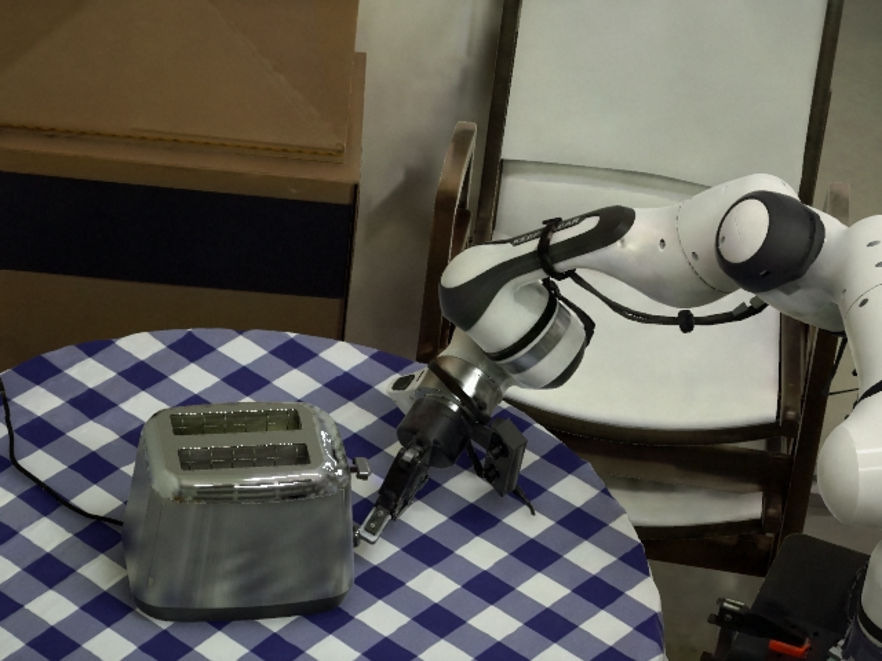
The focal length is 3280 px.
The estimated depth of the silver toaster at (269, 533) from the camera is 345 cm.
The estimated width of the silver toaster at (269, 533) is 25 cm.
